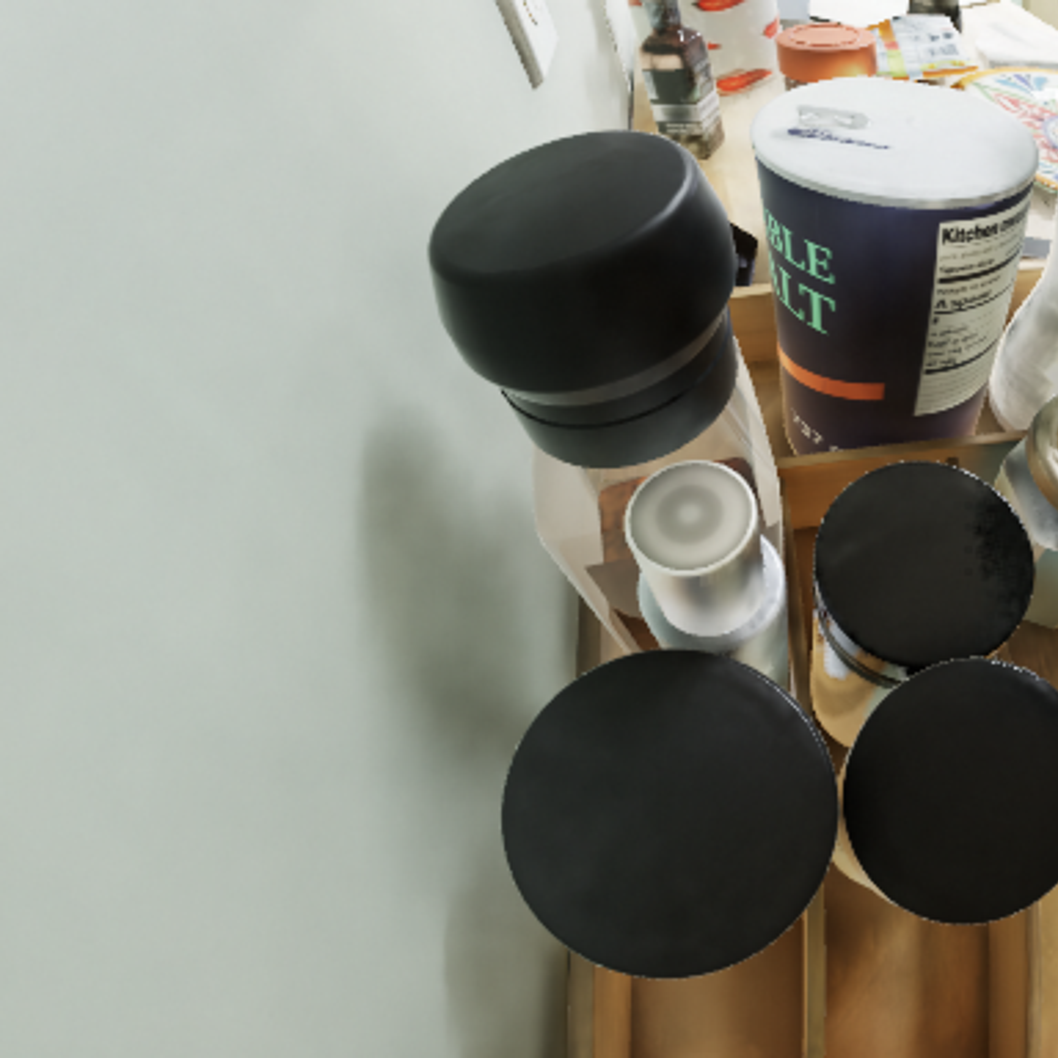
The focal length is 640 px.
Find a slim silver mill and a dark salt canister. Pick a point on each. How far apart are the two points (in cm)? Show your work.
Slim silver mill: pixel (684, 602), depth ~ 9.0 cm
Dark salt canister: pixel (902, 232), depth ~ 13.5 cm
Difference across the image ~ 10.4 cm
Depth difference = 13.5 - 9.0 = 4.5 cm
Straight-line distance = sqrt(difference across the image**2 + depth difference**2) = sqrt(10.4**2 + 4.5**2) = 11.3 cm
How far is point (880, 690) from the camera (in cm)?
13.3
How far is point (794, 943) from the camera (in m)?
0.172
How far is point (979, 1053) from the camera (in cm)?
13.3
